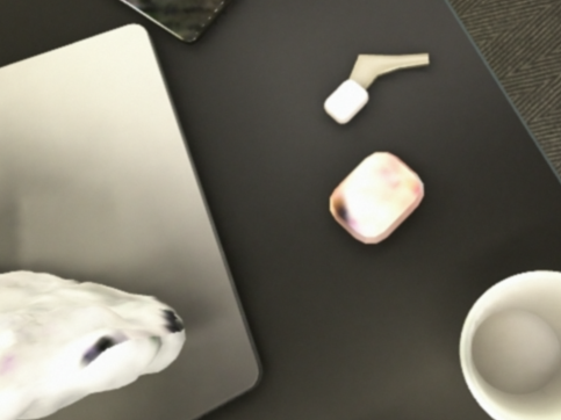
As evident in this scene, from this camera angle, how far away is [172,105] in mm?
542

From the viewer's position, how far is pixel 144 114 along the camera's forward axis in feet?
1.761

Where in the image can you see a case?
[383, 207]

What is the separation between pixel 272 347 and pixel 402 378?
0.298 ft

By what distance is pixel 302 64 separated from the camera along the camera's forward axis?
1.781 feet

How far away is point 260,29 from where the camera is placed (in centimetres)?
55.3

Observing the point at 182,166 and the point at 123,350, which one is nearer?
the point at 123,350

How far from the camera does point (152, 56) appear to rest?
0.544 metres

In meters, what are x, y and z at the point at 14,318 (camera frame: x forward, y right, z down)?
(0.408, -0.151, 0.062)

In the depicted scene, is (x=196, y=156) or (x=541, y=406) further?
(x=196, y=156)

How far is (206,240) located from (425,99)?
18.7 centimetres

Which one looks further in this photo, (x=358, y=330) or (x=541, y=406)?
(x=358, y=330)

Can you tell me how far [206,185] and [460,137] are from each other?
18.6 centimetres

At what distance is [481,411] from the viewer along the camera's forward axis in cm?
48.3

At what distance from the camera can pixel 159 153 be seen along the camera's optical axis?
52.9 cm

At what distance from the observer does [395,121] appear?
52.5cm

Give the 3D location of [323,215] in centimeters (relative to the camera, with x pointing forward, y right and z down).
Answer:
(52.1, 3.1, 0.4)

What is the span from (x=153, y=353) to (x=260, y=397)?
0.465 feet

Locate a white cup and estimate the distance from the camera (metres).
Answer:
(551, 325), 0.475 metres
